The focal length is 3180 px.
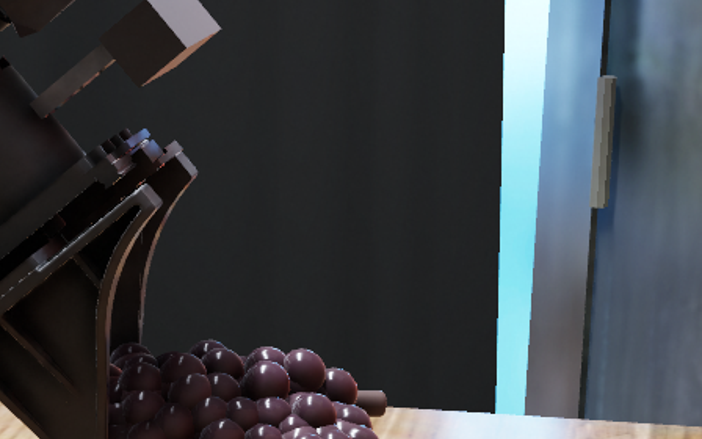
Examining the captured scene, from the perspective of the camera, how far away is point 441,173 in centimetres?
289.4

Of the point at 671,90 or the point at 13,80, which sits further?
the point at 671,90

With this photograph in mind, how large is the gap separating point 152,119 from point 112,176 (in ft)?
5.447

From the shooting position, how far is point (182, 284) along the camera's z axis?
2.934 meters

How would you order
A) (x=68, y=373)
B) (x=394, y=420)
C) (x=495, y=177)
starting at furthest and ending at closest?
1. (x=495, y=177)
2. (x=394, y=420)
3. (x=68, y=373)

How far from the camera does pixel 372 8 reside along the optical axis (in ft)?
9.431

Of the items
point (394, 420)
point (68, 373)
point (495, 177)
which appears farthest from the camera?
point (495, 177)

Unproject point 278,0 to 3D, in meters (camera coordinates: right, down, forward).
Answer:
(-0.066, -0.198, 2.883)

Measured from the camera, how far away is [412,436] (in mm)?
1712

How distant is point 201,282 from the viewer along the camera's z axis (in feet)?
9.611

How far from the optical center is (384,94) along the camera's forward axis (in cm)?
288.6

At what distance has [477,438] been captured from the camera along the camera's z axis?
1.715 m

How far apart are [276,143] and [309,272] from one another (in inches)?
4.78

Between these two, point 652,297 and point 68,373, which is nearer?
point 68,373

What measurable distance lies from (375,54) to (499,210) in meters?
0.182

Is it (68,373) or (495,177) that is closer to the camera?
(68,373)

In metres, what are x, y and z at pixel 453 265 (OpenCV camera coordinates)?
(0.094, 0.042, 2.904)

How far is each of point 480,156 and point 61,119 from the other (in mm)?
382

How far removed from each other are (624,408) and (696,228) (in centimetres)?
18.3

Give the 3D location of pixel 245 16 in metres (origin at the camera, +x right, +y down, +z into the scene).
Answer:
(-0.096, -0.184, 2.884)

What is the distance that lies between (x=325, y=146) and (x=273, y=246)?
0.351ft

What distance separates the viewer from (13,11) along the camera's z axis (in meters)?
1.270

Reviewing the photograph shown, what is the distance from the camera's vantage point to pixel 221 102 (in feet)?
9.510
